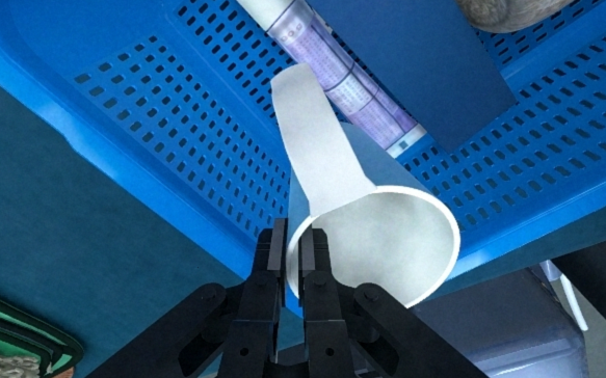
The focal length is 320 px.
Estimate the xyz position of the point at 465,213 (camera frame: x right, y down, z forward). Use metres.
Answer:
(0.103, 0.016, 0.204)

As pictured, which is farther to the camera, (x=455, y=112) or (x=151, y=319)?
(x=151, y=319)

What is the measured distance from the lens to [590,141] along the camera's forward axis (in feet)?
0.597

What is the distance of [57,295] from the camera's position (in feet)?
1.172

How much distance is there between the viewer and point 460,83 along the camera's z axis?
0.641ft

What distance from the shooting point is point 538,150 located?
0.197 m

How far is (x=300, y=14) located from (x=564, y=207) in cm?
18.1

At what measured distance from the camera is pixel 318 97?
126mm

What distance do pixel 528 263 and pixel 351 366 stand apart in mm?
341

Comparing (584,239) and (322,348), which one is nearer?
(322,348)

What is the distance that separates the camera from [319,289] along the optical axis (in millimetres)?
115

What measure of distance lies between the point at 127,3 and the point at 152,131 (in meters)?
0.078

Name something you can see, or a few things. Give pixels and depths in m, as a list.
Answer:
- blue basket [16, 21]: 0.130 m
- dark blue box [428, 70]: 0.189 m

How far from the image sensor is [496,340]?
1.439 feet

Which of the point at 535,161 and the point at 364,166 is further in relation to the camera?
the point at 535,161

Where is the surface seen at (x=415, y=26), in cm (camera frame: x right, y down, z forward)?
(6.1, -8.9, 17.5)

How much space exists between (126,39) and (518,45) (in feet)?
0.832

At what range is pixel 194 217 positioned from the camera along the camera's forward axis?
0.559ft
